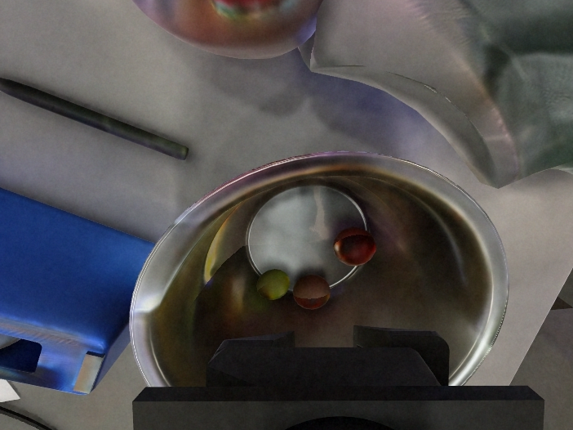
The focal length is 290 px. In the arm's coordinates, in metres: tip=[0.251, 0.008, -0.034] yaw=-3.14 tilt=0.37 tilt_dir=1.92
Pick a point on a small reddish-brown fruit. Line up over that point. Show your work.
Small reddish-brown fruit: at (304, 294)
Spot straight below the gripper: (312, 284)
Offset right in the image ≈ -0.007 m
Offset up in the image ≈ -0.006 m
Image right, in the arm's axes = (cos(yaw), sin(yaw)) = (cos(-3.14), sin(-3.14)) = (-1.000, -0.002)
Image up, in the arm's axes = (-sin(yaw), cos(yaw)) = (0.002, -1.000)
Move = offset right × image right + offset up × image up = -0.007 × (-1.000, -0.002) + (-0.006) × (0.002, -1.000) = (0.007, 0.006) m
Goal = tip + move = (0.251, 0.008) + (0.007, 0.006) = (0.258, 0.014) m
Length of the move = √(0.007² + 0.006²) = 0.009 m
Lined up before the move (within 0.02 m)? 0.009 < 0.02, so yes
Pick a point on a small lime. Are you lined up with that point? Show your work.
Small lime: at (279, 283)
Spot straight below the gripper: (312, 284)
Offset right in the image ≈ -0.025 m
Offset up in the image ≈ 0.003 m
Image right, in the arm's axes = (cos(yaw), sin(yaw)) = (cos(-3.14), sin(-3.14)) = (-1.000, -0.002)
Image up, in the arm's axes = (-sin(yaw), cos(yaw)) = (0.002, -1.000)
Move = offset right × image right + offset up × image up = -0.025 × (-1.000, -0.002) + 0.003 × (0.002, -1.000) = (0.025, -0.003) m
Goal = tip + move = (0.251, 0.008) + (0.025, -0.003) = (0.276, 0.005) m
Length of the move = √(0.025² + (-0.003)²) = 0.025 m
Lined up (within 0.02 m)? 0.025 ≥ 0.02, so no
